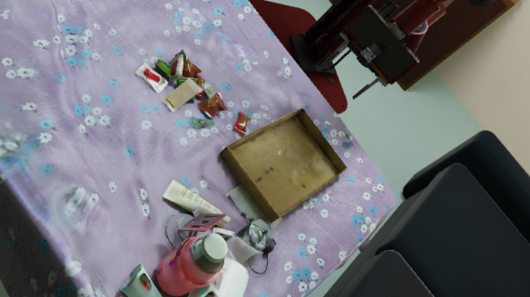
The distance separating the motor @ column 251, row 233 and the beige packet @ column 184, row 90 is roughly 1.2 feet.
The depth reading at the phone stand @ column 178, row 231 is 4.0 feet.
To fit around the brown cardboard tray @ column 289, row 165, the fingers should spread 0.7 feet.
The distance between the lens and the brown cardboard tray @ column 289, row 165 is 4.9 feet.
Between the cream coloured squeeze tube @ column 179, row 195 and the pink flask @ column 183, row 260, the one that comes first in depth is the pink flask.
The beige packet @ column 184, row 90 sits 4.6 feet from the camera.
